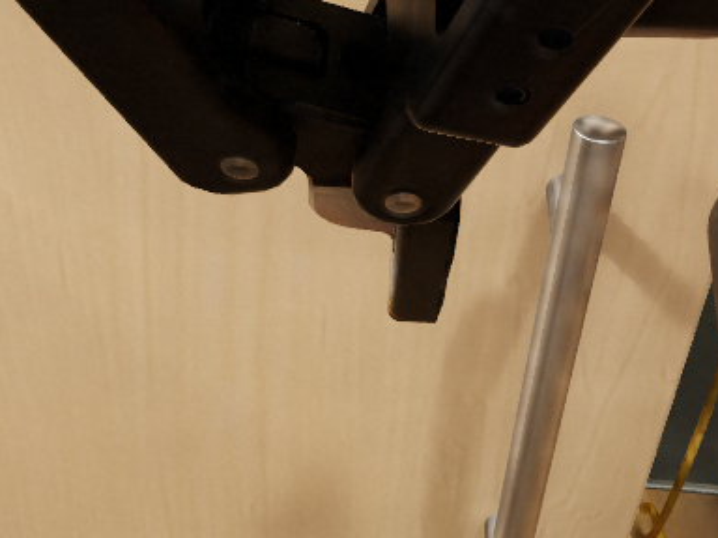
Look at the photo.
From where the camera is, is the spot at <580, 395> the more distant one compared to the spot at <698, 126>? (yes/no)
yes

Between the spot at <436, 445> and the spot at <371, 208>, which is nearer the lens? Answer in a sentence.
The nearer one is the spot at <371, 208>.

Judge whether the spot at <103, 415> lies more than 100 millimeters away from the camera. (yes/no)
yes

Report the depth value at the spot at <689, 415>. Report lengths in millimetres. Answer in a sentence.
Its depth is about 1073 millimeters.

Less than 230 millimeters between the lens and the spot at <219, 283>? (yes/no)
no

Between the spot at <689, 415> and the spot at <436, 445>, how far is it, in millimetres? Tell me briefly.
Roughly 809 millimeters.

